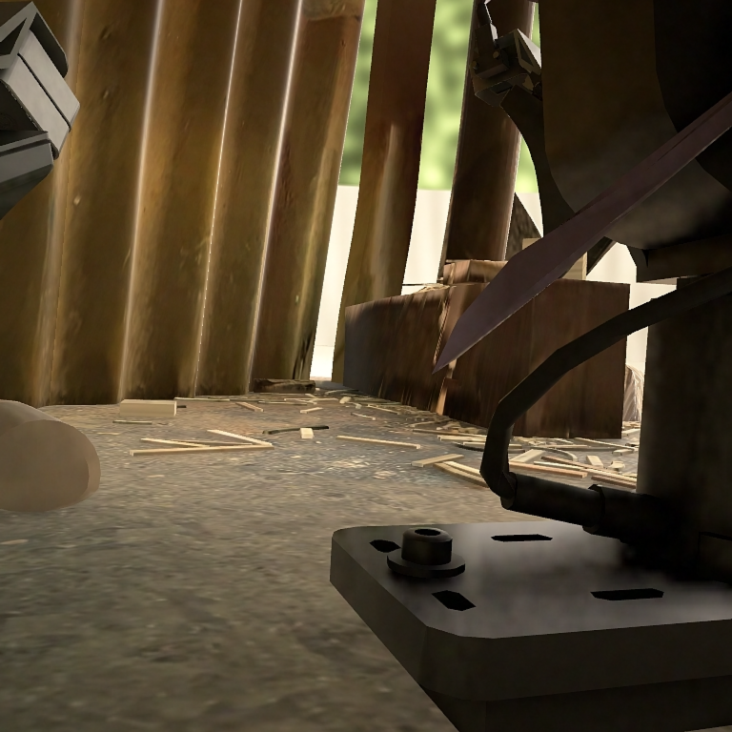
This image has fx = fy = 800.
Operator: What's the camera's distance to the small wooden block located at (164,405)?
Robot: The small wooden block located at (164,405) has a depth from the camera of 543 mm.
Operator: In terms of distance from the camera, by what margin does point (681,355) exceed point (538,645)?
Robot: The depth of point (681,355) exceeds that of point (538,645) by 47 mm.
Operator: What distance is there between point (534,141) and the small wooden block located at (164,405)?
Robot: distance from point (534,141) to the small wooden block located at (164,405) is roughly 301 mm
